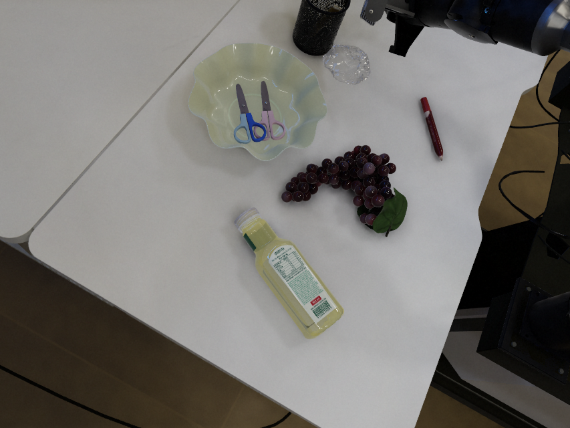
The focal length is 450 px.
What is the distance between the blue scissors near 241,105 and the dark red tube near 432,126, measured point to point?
The estimated distance from the dark red tube near 432,126 to the blue scissors near 241,105 is 0.35 m.
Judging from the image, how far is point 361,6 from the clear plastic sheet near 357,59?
The distance of point 361,6 from the clear plastic sheet near 357,59 is about 0.17 m.
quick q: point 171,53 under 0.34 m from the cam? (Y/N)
N.
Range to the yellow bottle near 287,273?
The distance between the lens and the yellow bottle near 287,273 is 0.62 m.
